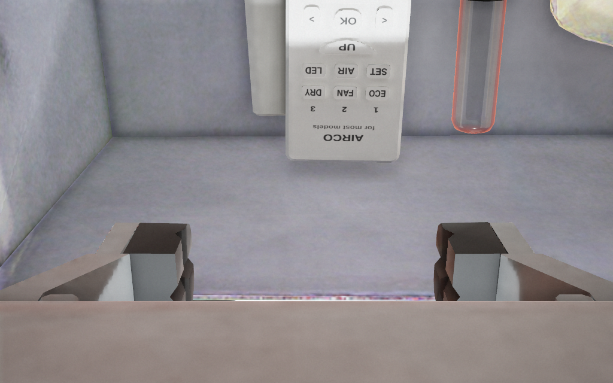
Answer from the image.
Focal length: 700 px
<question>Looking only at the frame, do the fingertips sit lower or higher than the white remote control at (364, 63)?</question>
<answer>Lower.</answer>
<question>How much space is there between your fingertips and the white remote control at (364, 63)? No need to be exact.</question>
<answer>0.12 metres.</answer>
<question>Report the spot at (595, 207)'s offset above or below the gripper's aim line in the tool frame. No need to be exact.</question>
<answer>0.03 metres down.</answer>
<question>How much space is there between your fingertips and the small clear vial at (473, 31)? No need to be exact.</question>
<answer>0.16 metres.</answer>
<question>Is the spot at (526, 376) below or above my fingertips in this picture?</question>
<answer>Below.</answer>
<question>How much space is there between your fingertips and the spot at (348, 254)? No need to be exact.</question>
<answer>0.07 metres.</answer>
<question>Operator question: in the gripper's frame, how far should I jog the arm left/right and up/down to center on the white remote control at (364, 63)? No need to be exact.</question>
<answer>0.02 metres right, 0.02 metres up.</answer>
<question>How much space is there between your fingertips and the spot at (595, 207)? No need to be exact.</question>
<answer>0.14 metres.</answer>
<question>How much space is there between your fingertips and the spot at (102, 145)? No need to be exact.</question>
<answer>0.18 metres.</answer>
